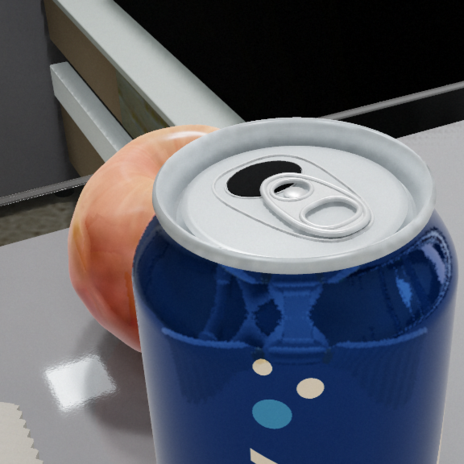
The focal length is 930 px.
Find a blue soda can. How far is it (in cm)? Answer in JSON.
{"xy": [310, 345], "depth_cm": 16.1}
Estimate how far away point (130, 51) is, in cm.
146.7
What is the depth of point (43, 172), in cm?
197.1
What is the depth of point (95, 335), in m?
0.329
